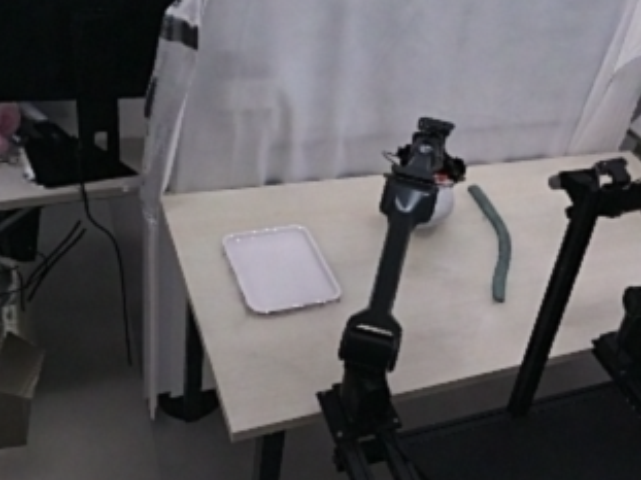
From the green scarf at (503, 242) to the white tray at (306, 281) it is 0.50 m.
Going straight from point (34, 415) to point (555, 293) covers 1.60 m.
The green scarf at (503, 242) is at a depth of 1.94 m.
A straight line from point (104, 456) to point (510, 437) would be 1.23 m long.
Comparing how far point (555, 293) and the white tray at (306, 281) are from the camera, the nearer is point (555, 293).
